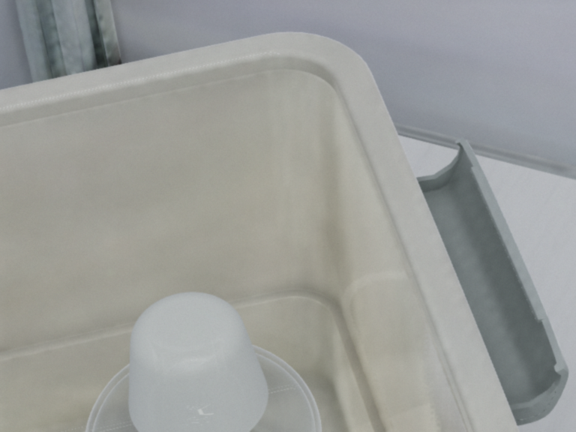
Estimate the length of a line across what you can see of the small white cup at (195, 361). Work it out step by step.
Actual span: about 4.1 cm
Edges: (129, 361), (258, 361)
Apparent span = 258 - 129 = 129 px
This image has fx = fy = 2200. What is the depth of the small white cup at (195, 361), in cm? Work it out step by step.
Depth = focal length * actual span / apparent span = 2200 * 4.1 / 129 = 69.9 cm
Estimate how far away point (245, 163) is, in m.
0.734
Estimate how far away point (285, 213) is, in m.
0.750
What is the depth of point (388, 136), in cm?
67.4
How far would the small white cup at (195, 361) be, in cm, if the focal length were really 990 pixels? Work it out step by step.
Depth = focal length * actual span / apparent span = 990 * 4.1 / 129 = 31.5 cm
